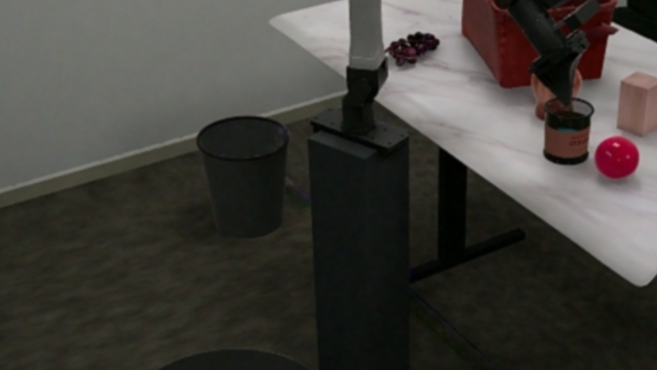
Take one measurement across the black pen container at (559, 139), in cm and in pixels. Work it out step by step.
Actual size ≈ 8.1 cm
Opposite edges: (545, 130), (590, 130)
Apparent size = 590 - 545 = 45 px
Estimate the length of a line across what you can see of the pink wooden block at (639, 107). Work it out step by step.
Actual size ≈ 11.9 cm
Opposite edges: (636, 135), (643, 73)
Apparent size = √((643 - 636)² + (135 - 73)²) = 62 px
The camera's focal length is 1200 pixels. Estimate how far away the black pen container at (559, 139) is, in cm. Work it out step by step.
Depth = focal length × actual size / apparent size = 1200 × 8.1 / 45 = 216.0 cm
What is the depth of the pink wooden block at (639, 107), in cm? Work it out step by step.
Depth = focal length × actual size / apparent size = 1200 × 11.9 / 62 = 230.3 cm
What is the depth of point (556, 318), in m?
2.988
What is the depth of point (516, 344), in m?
2.897
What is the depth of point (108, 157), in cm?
362.1
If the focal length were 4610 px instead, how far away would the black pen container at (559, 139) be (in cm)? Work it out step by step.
Depth = focal length × actual size / apparent size = 4610 × 8.1 / 45 = 829.8 cm
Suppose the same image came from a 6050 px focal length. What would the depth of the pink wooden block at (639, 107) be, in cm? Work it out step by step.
Depth = focal length × actual size / apparent size = 6050 × 11.9 / 62 = 1161.2 cm
